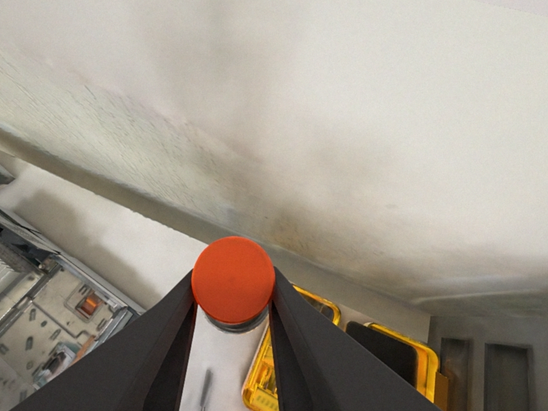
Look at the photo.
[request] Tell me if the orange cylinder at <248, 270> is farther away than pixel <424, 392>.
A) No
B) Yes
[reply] A
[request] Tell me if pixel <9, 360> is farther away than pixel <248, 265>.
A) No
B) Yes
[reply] B
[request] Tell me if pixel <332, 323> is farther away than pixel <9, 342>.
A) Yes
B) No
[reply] B
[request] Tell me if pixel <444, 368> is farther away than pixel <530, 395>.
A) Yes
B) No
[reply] A
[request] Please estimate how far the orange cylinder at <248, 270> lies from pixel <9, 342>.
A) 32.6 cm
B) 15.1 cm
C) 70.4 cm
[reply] A
